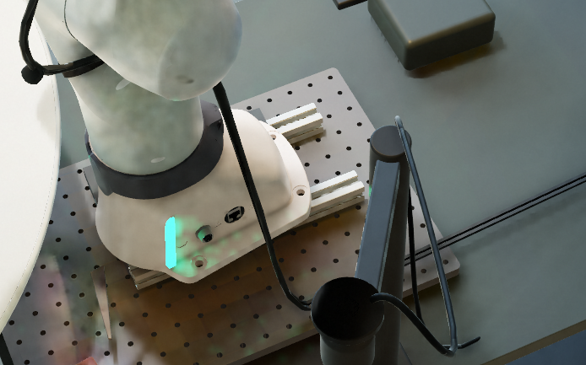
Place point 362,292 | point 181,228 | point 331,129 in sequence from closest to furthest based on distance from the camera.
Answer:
point 362,292 < point 181,228 < point 331,129

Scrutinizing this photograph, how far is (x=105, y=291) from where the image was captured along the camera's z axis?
1407 mm

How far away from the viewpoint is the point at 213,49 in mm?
1119

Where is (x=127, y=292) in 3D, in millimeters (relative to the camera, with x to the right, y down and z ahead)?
(-170, 114, 1444)

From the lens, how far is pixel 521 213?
149.8 cm

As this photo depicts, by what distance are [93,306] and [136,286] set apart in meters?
0.049

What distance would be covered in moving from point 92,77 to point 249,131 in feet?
0.731

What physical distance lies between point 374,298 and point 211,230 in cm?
60.7

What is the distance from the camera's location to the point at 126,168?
51.59 inches

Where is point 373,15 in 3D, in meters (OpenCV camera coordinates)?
(0.095, -0.197, 1.650)

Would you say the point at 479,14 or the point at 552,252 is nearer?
the point at 552,252

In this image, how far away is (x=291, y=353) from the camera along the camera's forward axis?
1409 mm

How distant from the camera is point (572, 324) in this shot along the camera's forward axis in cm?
141.5

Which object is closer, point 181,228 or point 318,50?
point 181,228

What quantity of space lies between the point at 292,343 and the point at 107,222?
0.732 ft

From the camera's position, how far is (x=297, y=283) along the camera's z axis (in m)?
1.442

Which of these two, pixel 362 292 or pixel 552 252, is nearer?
pixel 362 292

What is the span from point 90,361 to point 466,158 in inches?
18.46

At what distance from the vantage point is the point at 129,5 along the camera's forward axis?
43.72 inches

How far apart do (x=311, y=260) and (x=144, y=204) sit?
205mm

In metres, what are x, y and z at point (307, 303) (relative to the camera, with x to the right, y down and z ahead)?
(0.015, 0.122, 1.411)

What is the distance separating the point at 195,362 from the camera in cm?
139.3

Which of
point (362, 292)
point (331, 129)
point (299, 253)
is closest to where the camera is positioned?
point (362, 292)
